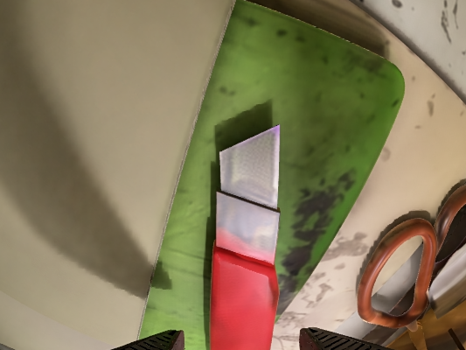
1. Should the end effector go left or right so it's aligned with the point at (x=92, y=332)?
In this image, the point at (x=92, y=332) sits on the gripper's left.
2. Which is closer to the gripper's fingertips, the point at (x=35, y=346) or the point at (x=357, y=260)?
Given the point at (x=35, y=346) and the point at (x=357, y=260), the closer one to the gripper is the point at (x=357, y=260).
3. Please tell me how far I should go up or down in the gripper frame to center on the point at (x=92, y=332). In metres, please.
On the wrist cam picture, the point at (x=92, y=332) is away from where the fingers aim, vertically, by 0.026 m down.
4. How far forward until the jaws are level with the point at (x=92, y=332) (metres)?
The point at (x=92, y=332) lies ahead of the gripper tips, along the gripper axis, by 0.022 m.
